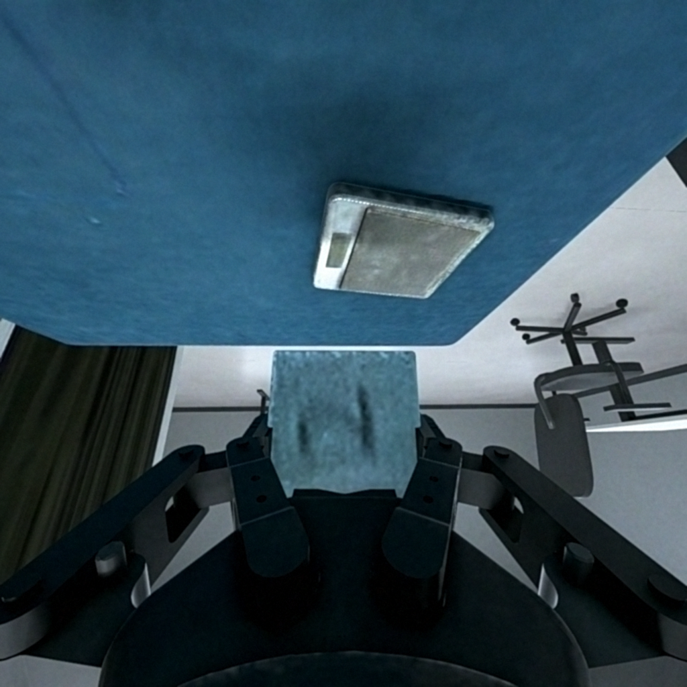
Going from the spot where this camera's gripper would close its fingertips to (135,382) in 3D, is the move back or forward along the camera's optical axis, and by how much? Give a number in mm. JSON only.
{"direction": "forward", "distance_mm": 601}

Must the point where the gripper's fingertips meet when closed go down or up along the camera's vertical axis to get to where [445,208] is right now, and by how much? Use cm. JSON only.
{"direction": "up", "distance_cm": 13.4}

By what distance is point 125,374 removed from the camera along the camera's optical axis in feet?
2.363

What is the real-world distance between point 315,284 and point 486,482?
0.682 feet

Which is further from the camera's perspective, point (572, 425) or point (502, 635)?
point (572, 425)

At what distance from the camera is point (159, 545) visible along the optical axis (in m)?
0.080

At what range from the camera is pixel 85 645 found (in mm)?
52

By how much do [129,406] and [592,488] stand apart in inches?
78.63

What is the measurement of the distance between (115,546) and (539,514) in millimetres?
107

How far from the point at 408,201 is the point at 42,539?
0.815 m

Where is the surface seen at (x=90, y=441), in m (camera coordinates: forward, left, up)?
(0.614, 0.557, -0.215)

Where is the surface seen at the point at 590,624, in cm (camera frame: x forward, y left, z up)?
(5.5, -4.9, -5.6)

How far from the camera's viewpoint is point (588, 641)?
0.053 m

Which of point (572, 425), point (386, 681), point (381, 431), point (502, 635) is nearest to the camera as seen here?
point (386, 681)

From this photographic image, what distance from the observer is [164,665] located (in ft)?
0.145

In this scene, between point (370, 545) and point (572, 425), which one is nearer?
point (370, 545)

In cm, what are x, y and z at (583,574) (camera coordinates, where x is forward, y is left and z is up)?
(6.1, -5.3, -5.1)

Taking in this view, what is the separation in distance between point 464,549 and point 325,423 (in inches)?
2.74

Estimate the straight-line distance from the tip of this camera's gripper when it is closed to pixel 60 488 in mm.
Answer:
720

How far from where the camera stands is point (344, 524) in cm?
7.1

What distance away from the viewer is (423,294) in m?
0.277

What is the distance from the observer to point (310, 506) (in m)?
0.077

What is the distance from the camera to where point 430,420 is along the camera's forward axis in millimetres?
139

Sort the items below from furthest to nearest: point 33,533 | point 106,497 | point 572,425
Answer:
point 572,425 → point 106,497 → point 33,533

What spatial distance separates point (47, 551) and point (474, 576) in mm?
93

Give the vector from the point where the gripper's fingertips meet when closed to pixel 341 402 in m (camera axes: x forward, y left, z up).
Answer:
(-0.026, 0.001, 0.016)
